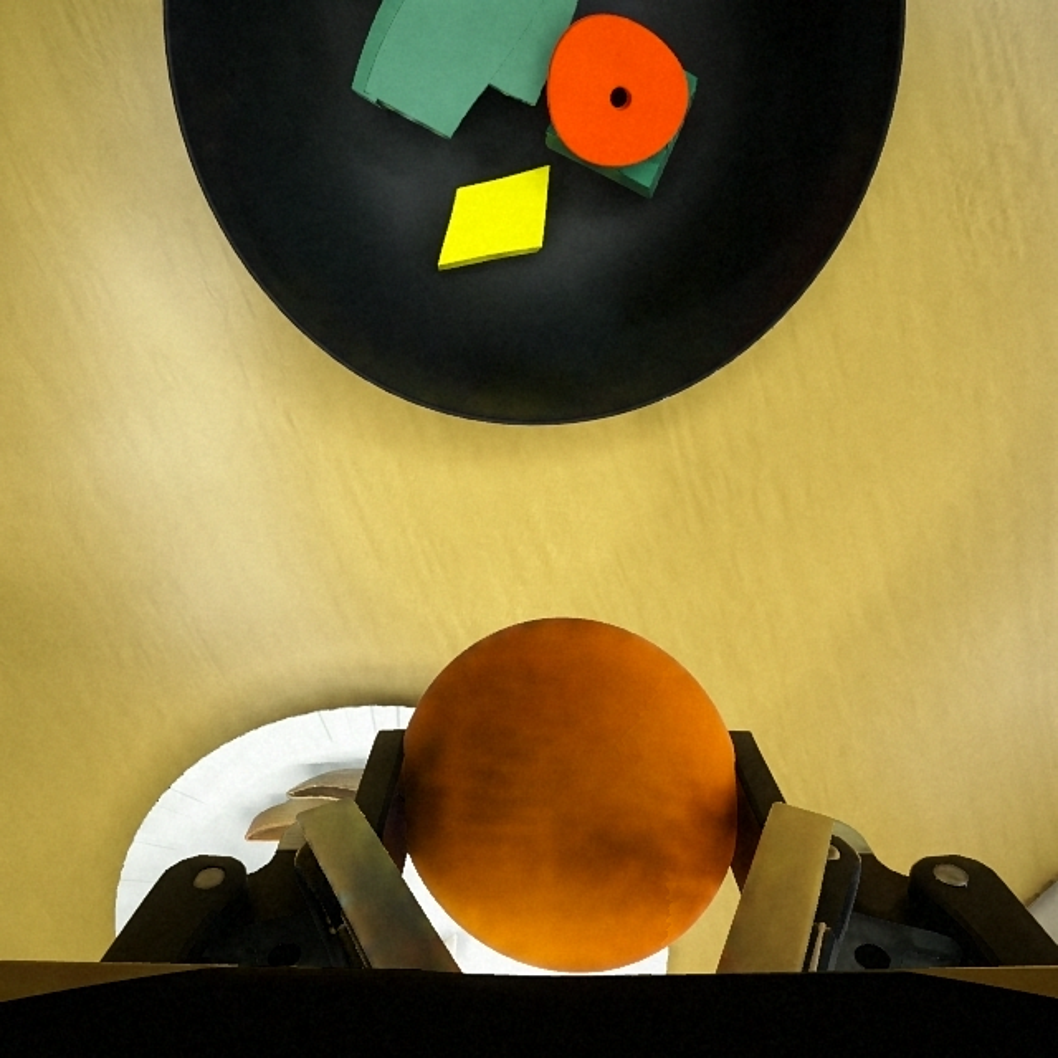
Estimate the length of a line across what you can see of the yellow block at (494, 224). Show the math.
Actual size ≈ 2.1 cm
Edge pixels: (486, 182), (501, 257)
Size in pixels = √((501 − 486)² + (257 − 182)²) = 76 px
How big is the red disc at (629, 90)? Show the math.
Actual size ≈ 3.6 cm
Edge pixels: (547, 90), (687, 90)
Size in pixels = 687 − 547 = 140 px
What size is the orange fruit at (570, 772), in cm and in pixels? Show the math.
Actual size ≈ 6.7 cm
Edge pixels: (567, 616), (574, 973)
Size in pixels = √((574 − 567)² + (973 − 616)²) = 357 px
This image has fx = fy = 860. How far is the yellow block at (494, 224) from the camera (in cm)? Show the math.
Depth = focal length × actual size / size in pixels = 860 × 2.1 / 76 = 23.8 cm
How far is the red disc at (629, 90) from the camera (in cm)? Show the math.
Depth = focal length × actual size / size in pixels = 860 × 3.6 / 140 = 22.1 cm
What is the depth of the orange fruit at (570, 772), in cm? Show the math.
Depth = focal length × actual size / size in pixels = 860 × 6.7 / 357 = 16.1 cm
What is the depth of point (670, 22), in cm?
24.8
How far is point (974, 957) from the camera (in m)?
0.124
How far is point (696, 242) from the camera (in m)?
0.258
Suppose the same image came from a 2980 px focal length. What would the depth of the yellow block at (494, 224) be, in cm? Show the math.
Depth = focal length × actual size / size in pixels = 2980 × 2.1 / 76 = 82.3 cm
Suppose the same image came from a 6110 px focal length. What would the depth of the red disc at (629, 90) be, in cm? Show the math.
Depth = focal length × actual size / size in pixels = 6110 × 3.6 / 140 = 157.1 cm
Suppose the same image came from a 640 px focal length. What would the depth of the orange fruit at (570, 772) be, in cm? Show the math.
Depth = focal length × actual size / size in pixels = 640 × 6.7 / 357 = 12.0 cm
